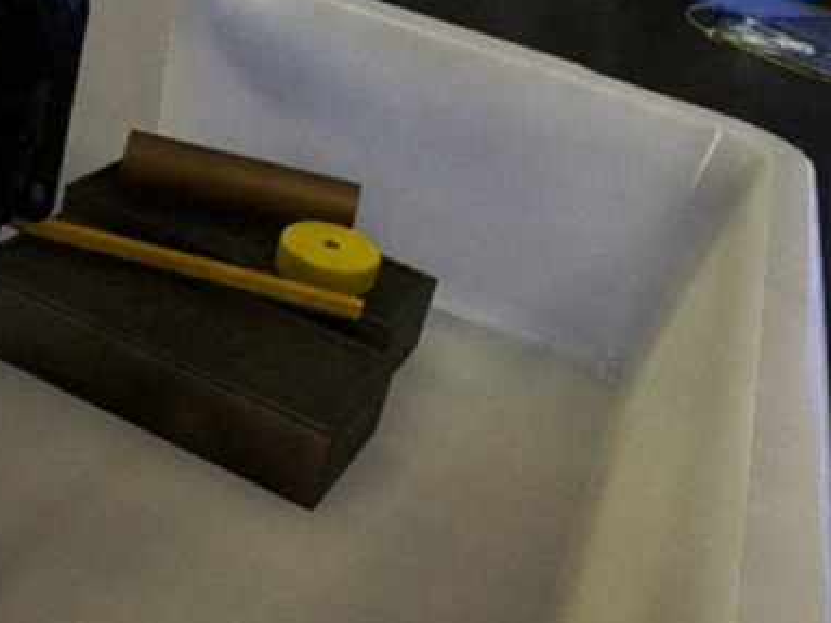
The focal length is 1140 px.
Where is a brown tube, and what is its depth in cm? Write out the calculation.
Location: (280, 189)
Edges: (123, 158), (356, 213)
Apparent size = √((356 − 123)² + (213 − 158)²) = 239 px
Physical size ≈ 8.2 cm
Depth = focal length × physical size / apparent size = 1140 × 8.2 / 239 = 39.1 cm
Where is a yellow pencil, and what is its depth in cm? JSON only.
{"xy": [57, 228], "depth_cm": 35.6}
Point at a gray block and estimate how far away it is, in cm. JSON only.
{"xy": [291, 386], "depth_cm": 31.9}
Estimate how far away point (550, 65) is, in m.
0.41
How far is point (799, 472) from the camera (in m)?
0.19
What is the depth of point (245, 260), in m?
0.37
